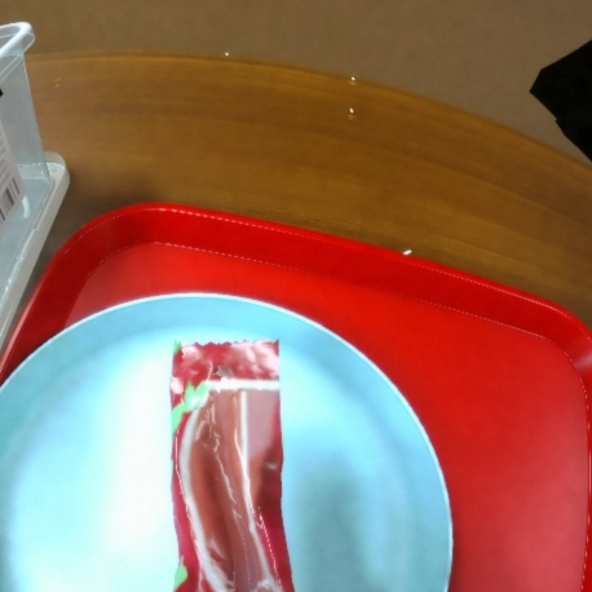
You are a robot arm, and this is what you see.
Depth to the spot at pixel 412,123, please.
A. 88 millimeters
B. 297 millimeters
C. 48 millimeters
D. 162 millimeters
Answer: B
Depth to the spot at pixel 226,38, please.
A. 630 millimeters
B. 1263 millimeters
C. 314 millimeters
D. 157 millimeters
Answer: C
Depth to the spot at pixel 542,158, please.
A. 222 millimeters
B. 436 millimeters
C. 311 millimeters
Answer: C
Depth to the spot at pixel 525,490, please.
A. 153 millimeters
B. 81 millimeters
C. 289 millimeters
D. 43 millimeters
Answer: A
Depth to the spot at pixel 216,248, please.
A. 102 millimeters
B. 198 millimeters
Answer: B
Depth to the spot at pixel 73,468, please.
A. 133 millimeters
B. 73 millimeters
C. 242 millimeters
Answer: A
